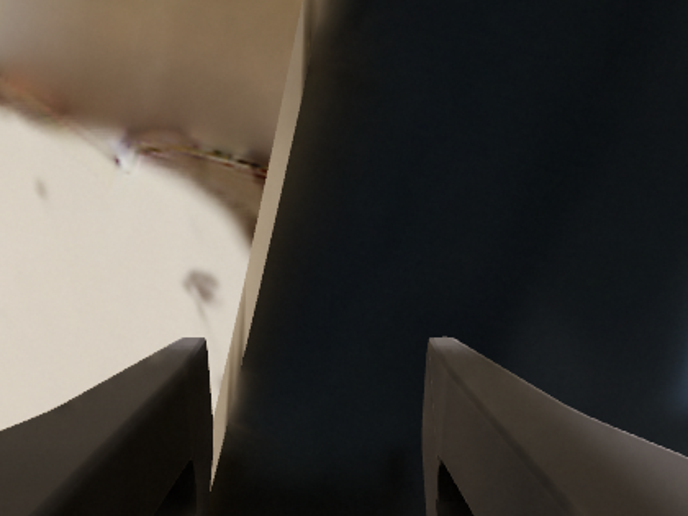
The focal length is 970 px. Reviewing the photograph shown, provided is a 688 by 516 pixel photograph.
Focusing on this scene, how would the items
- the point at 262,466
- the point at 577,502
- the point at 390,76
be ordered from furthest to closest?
the point at 262,466 → the point at 390,76 → the point at 577,502

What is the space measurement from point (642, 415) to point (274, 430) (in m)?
0.061

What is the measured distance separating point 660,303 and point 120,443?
0.095 metres

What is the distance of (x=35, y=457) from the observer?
5.9cm

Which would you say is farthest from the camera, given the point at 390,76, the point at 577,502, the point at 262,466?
the point at 262,466

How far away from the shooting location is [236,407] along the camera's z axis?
0.151 metres

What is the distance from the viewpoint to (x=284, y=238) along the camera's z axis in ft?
0.421

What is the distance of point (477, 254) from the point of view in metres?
0.129

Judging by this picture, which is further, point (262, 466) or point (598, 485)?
point (262, 466)

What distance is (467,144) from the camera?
0.382ft

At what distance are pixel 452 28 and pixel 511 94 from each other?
1.1cm

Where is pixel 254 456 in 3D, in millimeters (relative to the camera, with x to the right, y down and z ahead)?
(-15, 33, 158)

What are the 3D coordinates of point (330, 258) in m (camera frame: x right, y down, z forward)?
(-0.002, 0.000, 0.128)

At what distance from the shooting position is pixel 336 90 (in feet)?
0.374

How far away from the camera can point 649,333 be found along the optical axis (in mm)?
143

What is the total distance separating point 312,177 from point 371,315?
23 millimetres

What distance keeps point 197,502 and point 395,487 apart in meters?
0.076

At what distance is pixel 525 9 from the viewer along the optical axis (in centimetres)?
10.6

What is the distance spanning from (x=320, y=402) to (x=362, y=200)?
0.038 meters

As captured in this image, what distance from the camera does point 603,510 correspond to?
5.1 cm

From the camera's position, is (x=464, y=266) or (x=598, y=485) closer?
(x=598, y=485)

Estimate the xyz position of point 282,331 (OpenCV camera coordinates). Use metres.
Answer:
(-0.009, 0.011, 0.138)
